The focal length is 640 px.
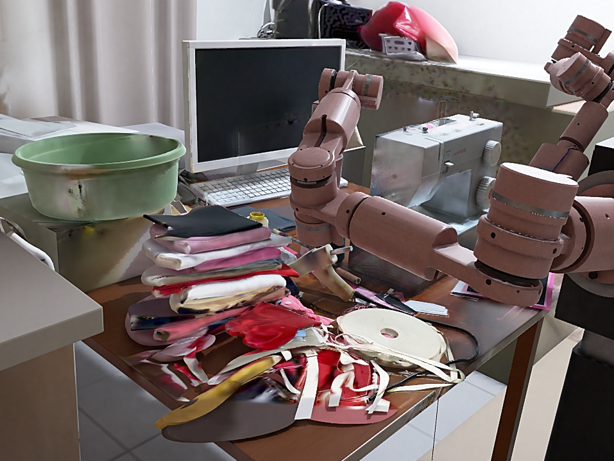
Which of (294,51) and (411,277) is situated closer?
(411,277)

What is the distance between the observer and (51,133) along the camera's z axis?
1903 mm

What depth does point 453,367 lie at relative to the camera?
102.2cm

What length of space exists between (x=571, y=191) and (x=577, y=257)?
0.100m

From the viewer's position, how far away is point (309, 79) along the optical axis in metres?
1.790

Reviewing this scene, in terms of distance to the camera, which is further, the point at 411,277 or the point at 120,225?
the point at 411,277

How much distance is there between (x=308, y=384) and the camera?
0.913 meters

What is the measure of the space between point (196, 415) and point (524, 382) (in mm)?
1052

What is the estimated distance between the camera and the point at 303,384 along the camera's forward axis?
0.919 meters

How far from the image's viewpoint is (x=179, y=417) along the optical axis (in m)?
0.837

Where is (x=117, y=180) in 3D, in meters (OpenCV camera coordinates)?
(-0.330, -0.087, 1.106)

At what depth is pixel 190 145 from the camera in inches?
62.43

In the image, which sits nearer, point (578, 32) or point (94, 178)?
point (94, 178)

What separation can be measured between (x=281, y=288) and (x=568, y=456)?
1.913ft

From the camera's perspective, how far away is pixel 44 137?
1.854m

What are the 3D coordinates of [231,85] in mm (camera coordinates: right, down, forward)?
(-191, -369, 1619)

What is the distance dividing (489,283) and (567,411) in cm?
54.1
